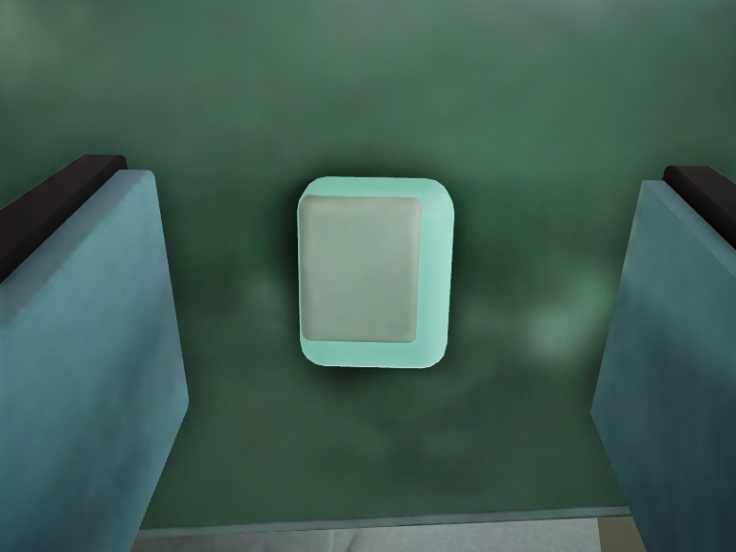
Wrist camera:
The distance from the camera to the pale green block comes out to 8 cm.
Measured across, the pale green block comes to 2 cm.
